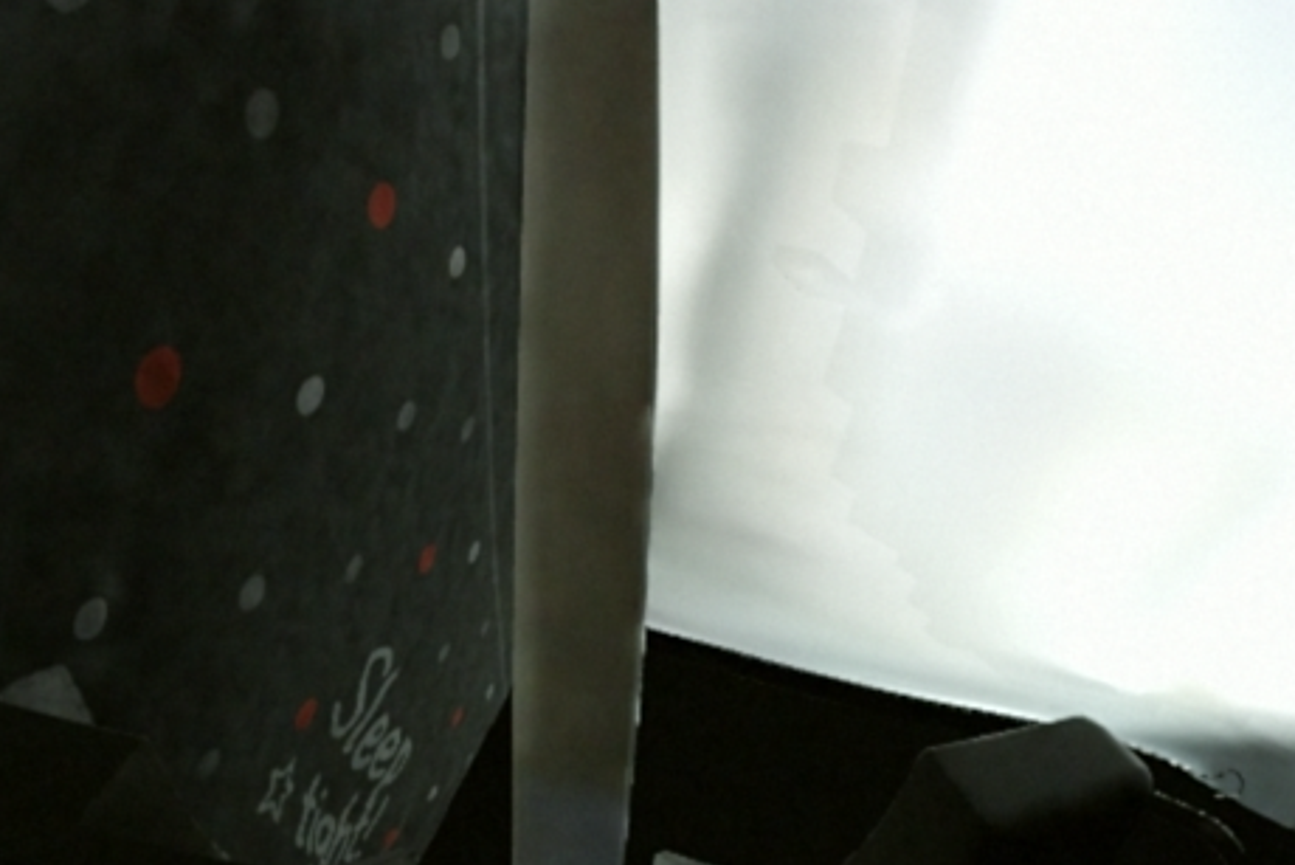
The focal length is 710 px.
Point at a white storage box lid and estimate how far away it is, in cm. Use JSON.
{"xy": [581, 102], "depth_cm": 9.8}
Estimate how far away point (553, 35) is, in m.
0.098
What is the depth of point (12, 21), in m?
0.060
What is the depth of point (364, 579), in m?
0.198
